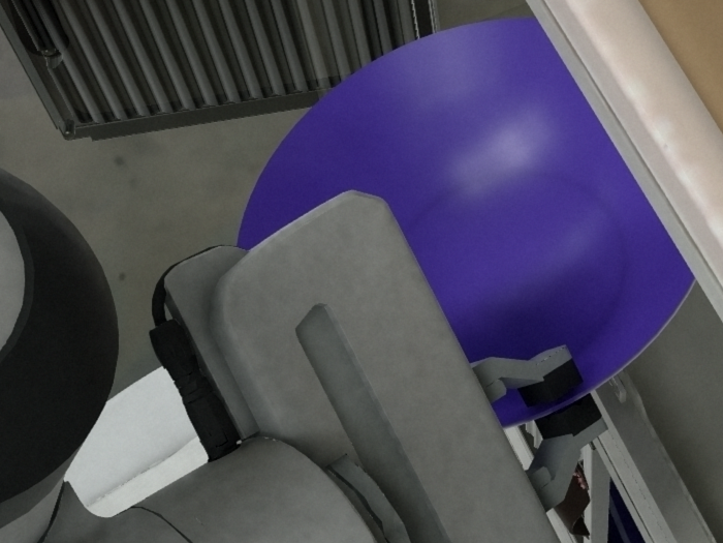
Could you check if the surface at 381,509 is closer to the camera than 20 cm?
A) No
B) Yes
A
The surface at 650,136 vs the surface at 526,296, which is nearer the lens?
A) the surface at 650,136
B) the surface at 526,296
A
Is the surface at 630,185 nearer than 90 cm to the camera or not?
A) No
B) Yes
B
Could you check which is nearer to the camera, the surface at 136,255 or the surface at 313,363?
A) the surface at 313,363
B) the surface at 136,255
A
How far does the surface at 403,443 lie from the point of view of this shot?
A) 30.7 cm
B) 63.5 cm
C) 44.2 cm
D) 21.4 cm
C
